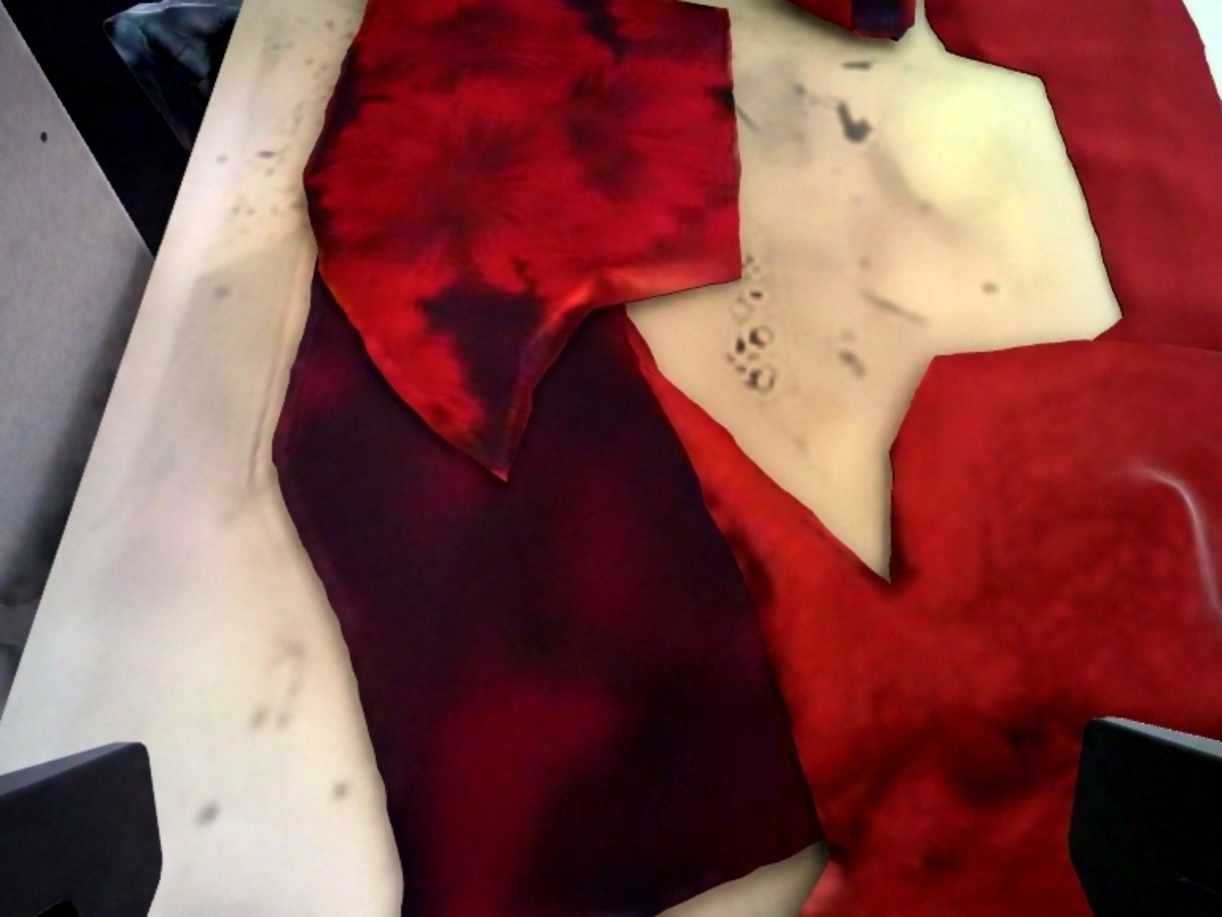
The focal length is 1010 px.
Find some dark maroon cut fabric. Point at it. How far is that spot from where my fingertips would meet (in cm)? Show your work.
Where the fingertips would meet: pixel (611, 795), depth ≈ 9.3 cm
Dark maroon cut fabric: pixel (551, 686), depth ≈ 37.9 cm
Forward = object depth − fingertip depth = 37.9 − 9.3 = 28.6 cm
Right of the fingertips ≈ -1.8 cm
Down from the fingertips ≈ 5.5 cm
Straight-line distance = √(forward² + right² + down²) = √(28.6² + (-1.8)² + 5.5²) = 29.2 cm
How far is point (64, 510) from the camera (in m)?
0.46
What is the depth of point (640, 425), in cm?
43.0
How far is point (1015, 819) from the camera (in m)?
0.33
